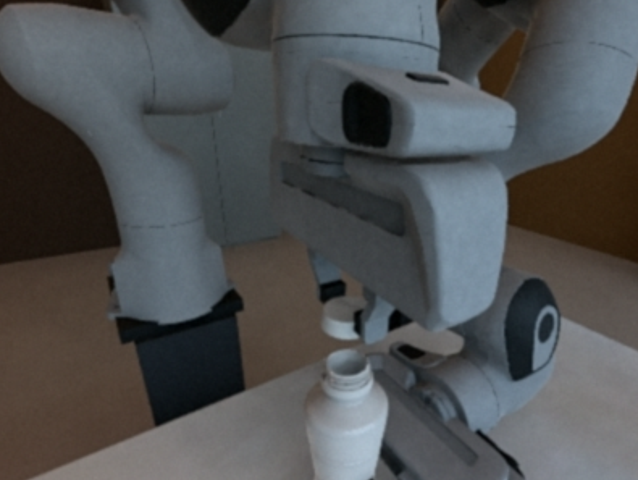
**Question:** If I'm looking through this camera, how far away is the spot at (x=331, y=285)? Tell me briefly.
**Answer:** 26.9 cm.

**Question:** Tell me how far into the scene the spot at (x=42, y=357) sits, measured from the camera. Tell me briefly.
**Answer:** Somewhere near 174.7 cm.

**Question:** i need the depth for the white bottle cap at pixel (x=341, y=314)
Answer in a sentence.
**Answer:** The camera is 24.8 cm from the white bottle cap at pixel (x=341, y=314).

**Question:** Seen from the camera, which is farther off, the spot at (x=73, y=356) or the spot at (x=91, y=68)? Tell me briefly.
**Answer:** Probably the spot at (x=73, y=356).

